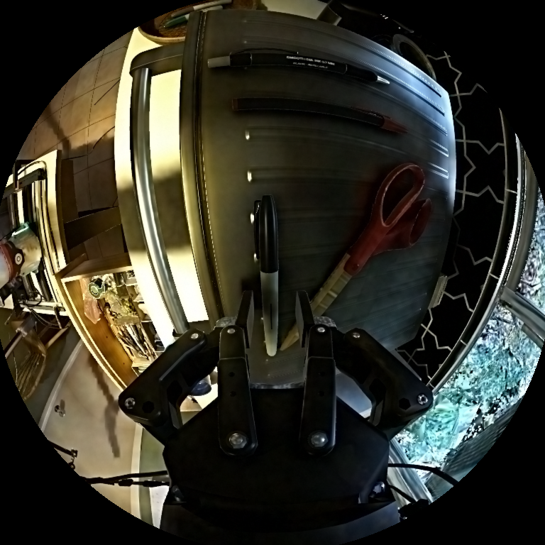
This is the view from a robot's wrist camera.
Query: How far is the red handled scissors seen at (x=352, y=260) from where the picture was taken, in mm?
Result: approx. 142 millimetres
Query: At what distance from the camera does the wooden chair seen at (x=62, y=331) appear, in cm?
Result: approx. 82.4 centimetres
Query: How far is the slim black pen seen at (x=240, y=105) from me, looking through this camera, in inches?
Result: approx. 3.2 inches
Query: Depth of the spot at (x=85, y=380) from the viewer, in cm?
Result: approx. 74.4 centimetres
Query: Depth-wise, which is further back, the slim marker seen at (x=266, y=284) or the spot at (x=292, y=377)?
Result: the spot at (x=292, y=377)
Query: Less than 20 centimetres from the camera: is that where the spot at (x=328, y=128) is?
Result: yes
